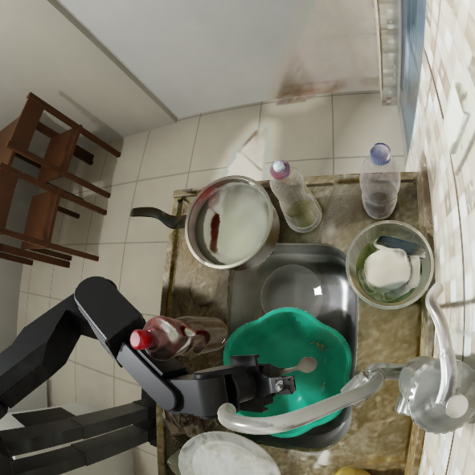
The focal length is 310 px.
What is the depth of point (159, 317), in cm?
44.1
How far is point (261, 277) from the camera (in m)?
0.74
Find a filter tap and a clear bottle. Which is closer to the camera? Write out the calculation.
Filter tap: pixel (433, 394), depth ≈ 21.5 cm
Clear bottle: pixel (289, 198), depth ≈ 46.3 cm
Comparison: 21.5 < 46.3
Answer: filter tap
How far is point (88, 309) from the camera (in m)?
0.48
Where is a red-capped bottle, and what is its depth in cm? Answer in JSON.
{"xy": [165, 340], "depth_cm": 42.0}
